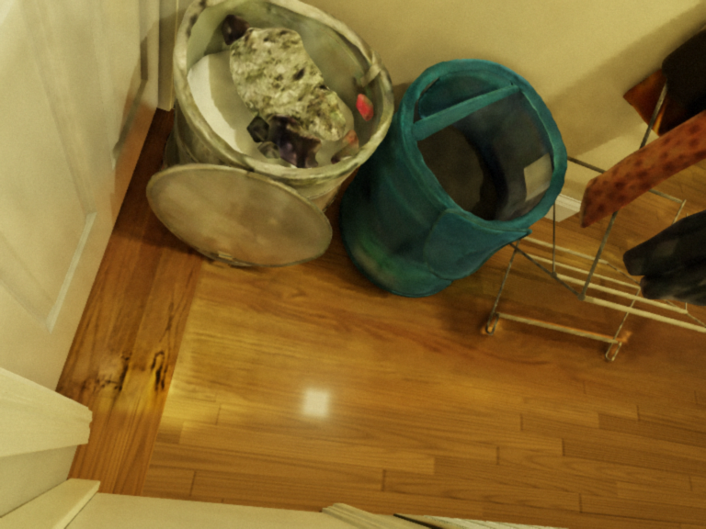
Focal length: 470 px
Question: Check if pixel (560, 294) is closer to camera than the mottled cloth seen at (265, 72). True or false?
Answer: false

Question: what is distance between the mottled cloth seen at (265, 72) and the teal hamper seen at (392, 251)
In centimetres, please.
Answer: 49.7

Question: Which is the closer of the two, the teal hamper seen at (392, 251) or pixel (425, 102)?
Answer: pixel (425, 102)

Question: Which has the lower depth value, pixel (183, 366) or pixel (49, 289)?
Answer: pixel (49, 289)

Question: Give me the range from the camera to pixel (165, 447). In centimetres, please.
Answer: 105.4

